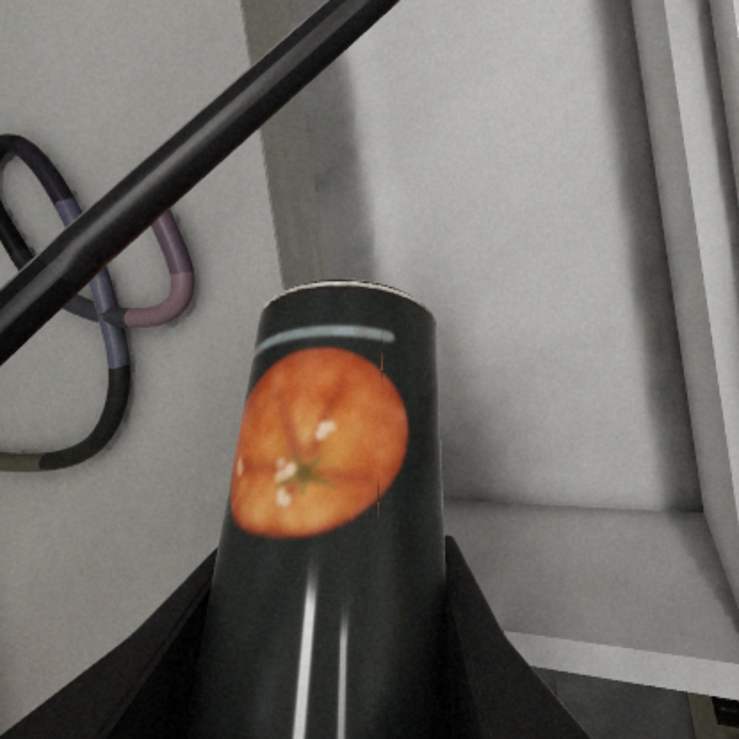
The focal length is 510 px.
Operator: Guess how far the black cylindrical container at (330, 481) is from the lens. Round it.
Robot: Approximately 9 cm.
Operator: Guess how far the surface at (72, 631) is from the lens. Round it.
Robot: Approximately 31 cm.
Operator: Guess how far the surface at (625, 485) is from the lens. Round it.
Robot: Approximately 36 cm.
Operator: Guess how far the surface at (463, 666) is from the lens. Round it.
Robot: Approximately 8 cm.
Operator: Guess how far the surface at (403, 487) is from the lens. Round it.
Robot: Approximately 9 cm.
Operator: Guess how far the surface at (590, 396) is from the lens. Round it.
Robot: Approximately 35 cm.
